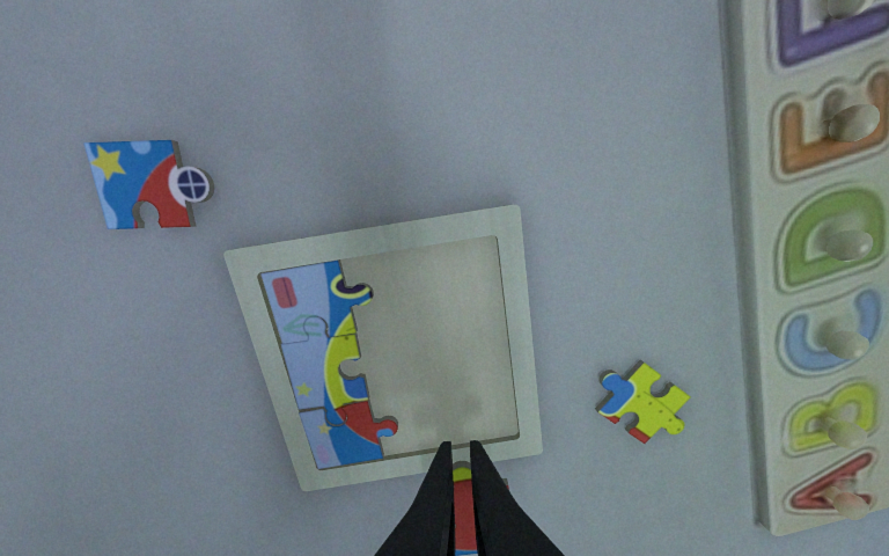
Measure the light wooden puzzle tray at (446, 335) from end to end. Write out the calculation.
True size ≈ 10.6 cm
Edge pixels: (261, 371), (531, 328)
Size in pixels = √((531 − 261)² + (371 − 328)²) = 273 px
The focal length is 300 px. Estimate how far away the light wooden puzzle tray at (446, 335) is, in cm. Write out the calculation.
Depth = focal length × true size / size in pixels = 300 × 10.6 / 273 = 11.6 cm
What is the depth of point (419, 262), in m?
0.11
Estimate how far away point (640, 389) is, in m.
0.13
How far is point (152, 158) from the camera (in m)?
0.10
